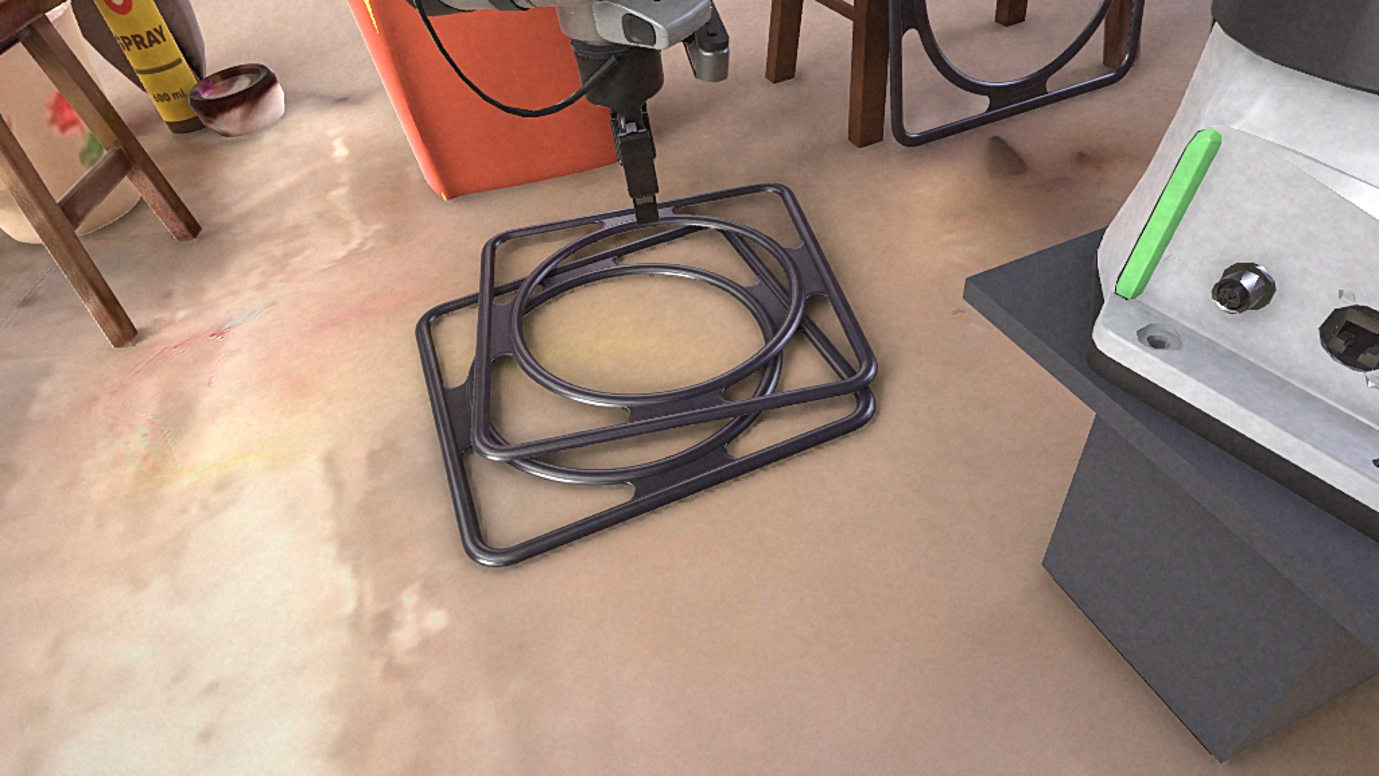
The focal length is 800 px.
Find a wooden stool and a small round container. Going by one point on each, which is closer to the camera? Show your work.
Wooden stool: at (24, 181), depth ~ 71.6 cm
Small round container: at (225, 100), depth ~ 111.1 cm
Depths: 71.6 < 111.1
Closer to the camera: wooden stool
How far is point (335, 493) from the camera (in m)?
0.622
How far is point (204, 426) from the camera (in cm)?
71.3
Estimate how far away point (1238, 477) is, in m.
0.280
